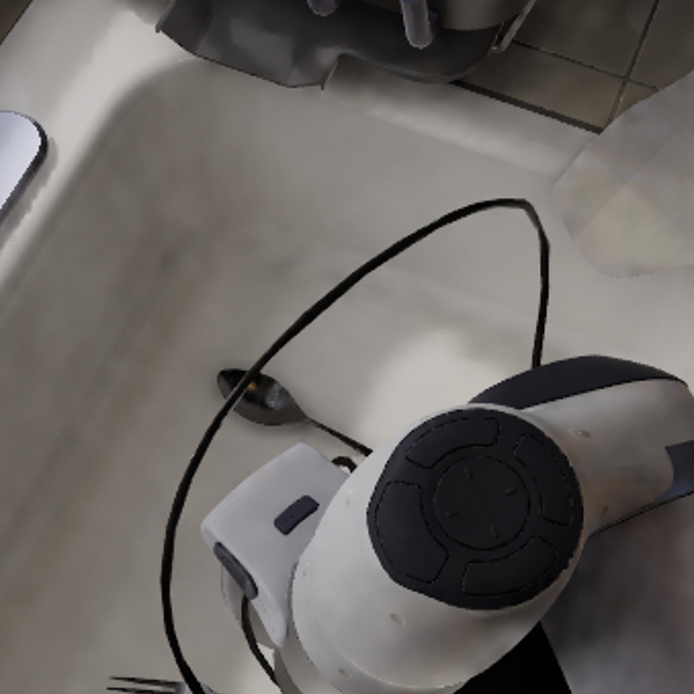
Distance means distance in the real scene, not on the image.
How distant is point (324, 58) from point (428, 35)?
82 mm

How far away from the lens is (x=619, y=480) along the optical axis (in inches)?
16.80

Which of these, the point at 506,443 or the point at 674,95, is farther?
the point at 674,95

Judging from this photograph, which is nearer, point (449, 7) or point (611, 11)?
point (449, 7)

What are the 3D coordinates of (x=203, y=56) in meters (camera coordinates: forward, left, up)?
(0.757, 0.089, 0.181)

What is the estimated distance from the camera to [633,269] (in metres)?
0.73

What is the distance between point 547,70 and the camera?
2.553ft

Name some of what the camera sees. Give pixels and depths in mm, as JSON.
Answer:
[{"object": "silver utensil", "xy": [269, 412], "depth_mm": 872}, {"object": "paper towel", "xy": [631, 215], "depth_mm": 732}]

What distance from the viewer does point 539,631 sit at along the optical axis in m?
0.56

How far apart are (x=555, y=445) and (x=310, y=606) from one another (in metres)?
0.13

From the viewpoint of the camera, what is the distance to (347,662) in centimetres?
47.1

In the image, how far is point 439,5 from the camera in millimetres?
703

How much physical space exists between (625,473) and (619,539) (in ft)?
0.09

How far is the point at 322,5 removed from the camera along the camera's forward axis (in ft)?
2.28

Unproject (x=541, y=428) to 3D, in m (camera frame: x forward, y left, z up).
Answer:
(0.412, -0.067, -0.028)

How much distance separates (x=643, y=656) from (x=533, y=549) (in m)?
0.08

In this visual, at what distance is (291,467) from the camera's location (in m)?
0.55
